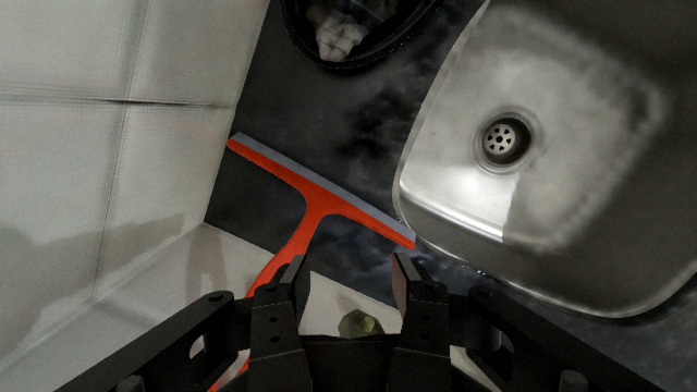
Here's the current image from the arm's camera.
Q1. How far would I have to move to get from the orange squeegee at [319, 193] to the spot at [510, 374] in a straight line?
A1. ~244 millimetres

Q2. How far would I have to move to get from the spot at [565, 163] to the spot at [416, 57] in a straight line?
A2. ~408 millimetres

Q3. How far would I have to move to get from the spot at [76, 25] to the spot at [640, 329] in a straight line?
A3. ~620 millimetres

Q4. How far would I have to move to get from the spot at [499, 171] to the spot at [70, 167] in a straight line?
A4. ~591 millimetres

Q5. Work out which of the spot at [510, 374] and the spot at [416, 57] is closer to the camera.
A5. The spot at [510, 374]

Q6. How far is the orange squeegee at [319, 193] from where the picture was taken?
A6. ~313 millimetres

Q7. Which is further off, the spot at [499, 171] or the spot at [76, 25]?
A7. The spot at [499, 171]

